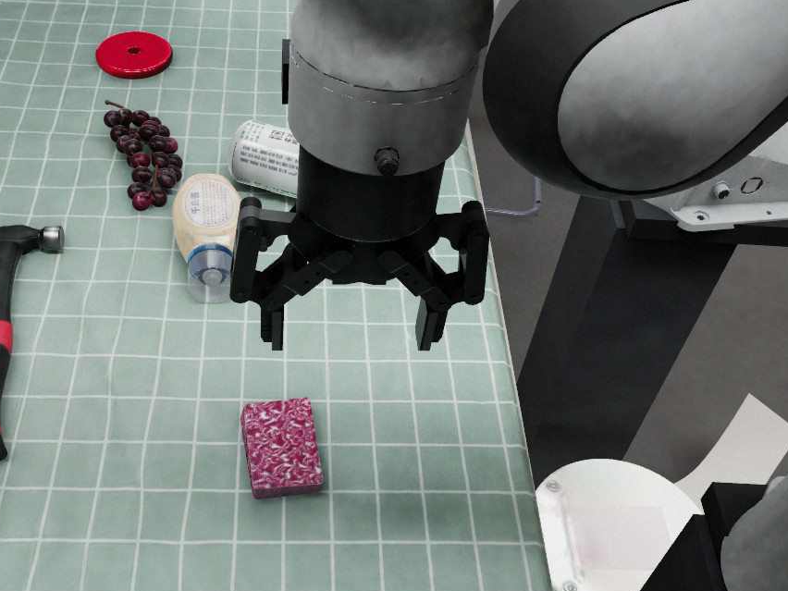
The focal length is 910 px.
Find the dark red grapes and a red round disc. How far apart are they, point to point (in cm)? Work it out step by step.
Dark red grapes: pixel (153, 131), depth ≈ 101.1 cm
Red round disc: pixel (127, 53), depth ≈ 115.1 cm
Difference across the image ≈ 14.6 cm
Depth difference = 115.1 - 101.1 = 14.0 cm
Distance = √(difference across the image² + depth difference²) = √(14.6² + 14.0²) = 20.2 cm
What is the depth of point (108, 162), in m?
1.03
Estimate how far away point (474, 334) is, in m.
0.89
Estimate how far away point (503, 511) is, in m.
0.76
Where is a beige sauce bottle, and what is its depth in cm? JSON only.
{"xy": [210, 224], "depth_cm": 90.7}
